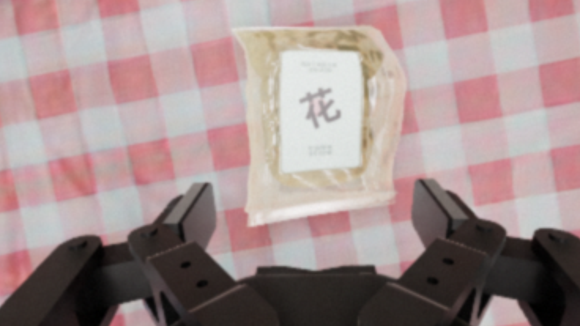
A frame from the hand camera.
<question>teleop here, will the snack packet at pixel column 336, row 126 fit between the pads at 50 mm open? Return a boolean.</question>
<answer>false</answer>
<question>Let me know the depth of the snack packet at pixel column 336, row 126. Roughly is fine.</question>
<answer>The range from the camera to the snack packet at pixel column 336, row 126 is 20 cm.</answer>
